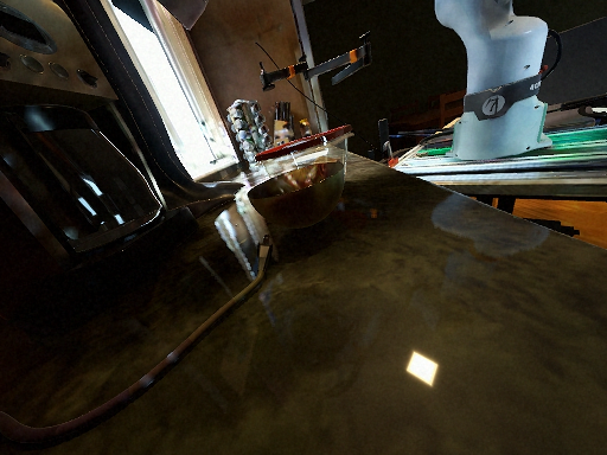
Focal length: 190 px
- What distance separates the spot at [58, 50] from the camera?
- 226 mm
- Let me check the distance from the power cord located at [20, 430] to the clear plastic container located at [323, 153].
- 333 mm
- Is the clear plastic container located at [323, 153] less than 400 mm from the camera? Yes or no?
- yes
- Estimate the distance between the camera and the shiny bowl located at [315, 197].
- 187 mm
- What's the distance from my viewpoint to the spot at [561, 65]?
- 726 mm
